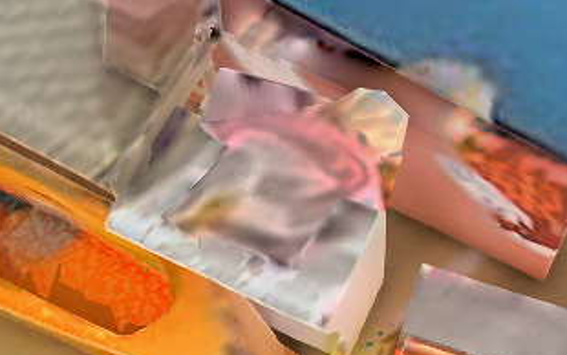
depth from camera for the small white box located at x=295, y=207 -> Around 54.5 cm
Distance from camera to the blue rectangular slab located at x=492, y=10: does it exceed 140 cm? -> No
How far off is the surface at x=363, y=152 from whoever took this picture? -> Around 53.9 cm
From where this photo was taken, how far away is the surface at x=441, y=288? -> Around 58.1 cm
Guess how far the surface at x=275, y=17 is from the lens. -> Around 58.3 cm
how far between the blue rectangular slab located at x=492, y=10 and the small white box located at x=295, y=207 -> Around 12.3 cm
